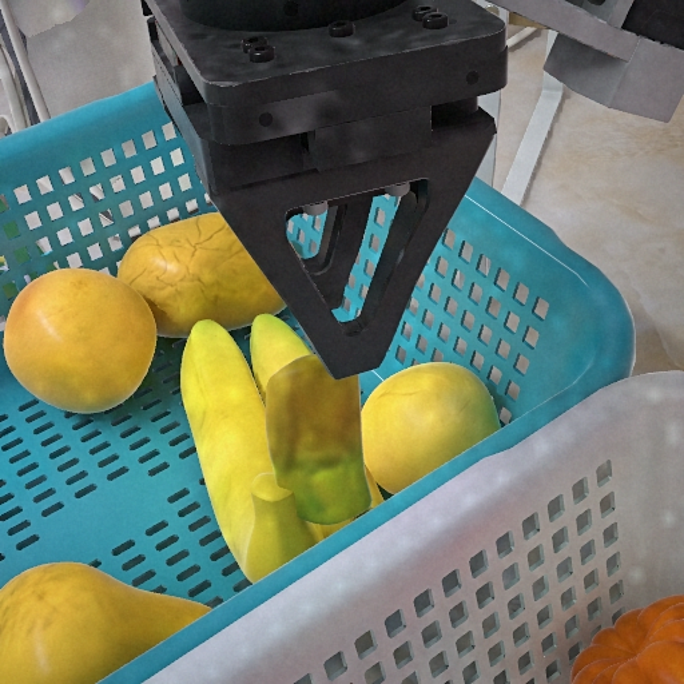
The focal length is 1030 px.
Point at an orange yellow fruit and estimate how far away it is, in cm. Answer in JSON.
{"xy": [83, 314], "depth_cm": 42.5}
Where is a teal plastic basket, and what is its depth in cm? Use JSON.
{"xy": [581, 327], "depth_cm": 35.8}
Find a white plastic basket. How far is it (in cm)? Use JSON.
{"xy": [648, 532], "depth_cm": 34.4}
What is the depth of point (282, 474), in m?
0.327
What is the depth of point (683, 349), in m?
0.477
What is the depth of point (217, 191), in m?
0.224
